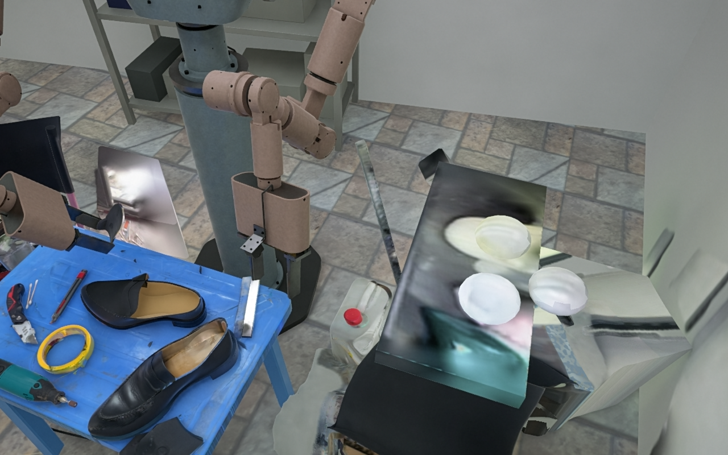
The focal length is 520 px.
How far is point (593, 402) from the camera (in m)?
1.45
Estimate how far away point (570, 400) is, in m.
1.26
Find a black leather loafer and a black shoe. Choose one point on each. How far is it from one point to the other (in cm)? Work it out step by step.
Black leather loafer: pixel (137, 392), depth ≈ 94.7 cm
Black shoe: pixel (161, 296), depth ≈ 112.9 cm
Gap across the image ≈ 15.3 cm
Depth gap = 112.9 - 94.7 = 18.2 cm
Straight-line distance = sqrt(gap across the image^2 + depth gap^2) = sqrt(15.3^2 + 18.2^2) = 23.8 cm
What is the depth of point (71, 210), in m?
1.03
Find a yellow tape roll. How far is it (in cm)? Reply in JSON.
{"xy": [41, 351], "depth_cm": 104.2}
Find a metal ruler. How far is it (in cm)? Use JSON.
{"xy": [247, 282], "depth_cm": 119.0}
